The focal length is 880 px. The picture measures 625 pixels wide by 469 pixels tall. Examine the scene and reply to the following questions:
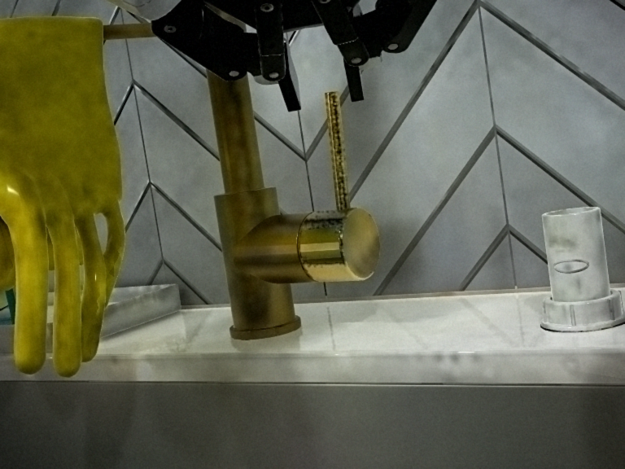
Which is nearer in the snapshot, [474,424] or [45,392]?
[474,424]

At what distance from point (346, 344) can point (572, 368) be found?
0.436 ft

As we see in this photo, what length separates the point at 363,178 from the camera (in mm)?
629

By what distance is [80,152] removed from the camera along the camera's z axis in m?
0.483

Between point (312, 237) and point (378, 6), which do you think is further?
point (312, 237)

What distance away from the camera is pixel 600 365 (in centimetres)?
41.5

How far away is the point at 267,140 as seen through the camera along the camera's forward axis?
2.186 feet

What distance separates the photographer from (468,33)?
0.574m

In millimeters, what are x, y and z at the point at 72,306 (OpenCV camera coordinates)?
(-124, 37, 454)

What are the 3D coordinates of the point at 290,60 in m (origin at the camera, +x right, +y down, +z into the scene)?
(-0.012, -0.090, 0.455)

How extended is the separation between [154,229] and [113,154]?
239mm

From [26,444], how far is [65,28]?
0.309 metres

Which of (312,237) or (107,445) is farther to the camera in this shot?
(107,445)

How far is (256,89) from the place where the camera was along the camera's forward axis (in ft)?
2.179

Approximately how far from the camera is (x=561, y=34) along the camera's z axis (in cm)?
54.4

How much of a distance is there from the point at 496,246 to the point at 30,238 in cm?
30.4

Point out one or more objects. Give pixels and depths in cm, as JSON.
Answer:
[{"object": "white cylinder", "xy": [574, 299], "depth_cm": 45.6}, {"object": "yellow rubber glove", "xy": [50, 145], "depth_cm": 46.7}, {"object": "tap", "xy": [268, 241], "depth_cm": 54.1}]

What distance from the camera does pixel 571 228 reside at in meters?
0.452
